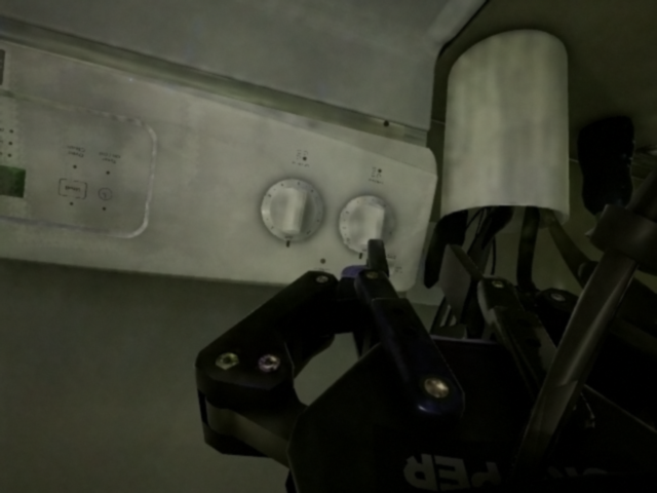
In the gripper's forward direction, the gap from the tips to the stove knob @ 368,217 measures fourteen centimetres.
Along the camera's viewing axis, the white utensil crock @ 506,140 is thirty-one centimetres out.
To center on the spot at 482,199, the arm must translate right.
From the fingertips, the distance to the spot at 381,191 comes to seventeen centimetres.
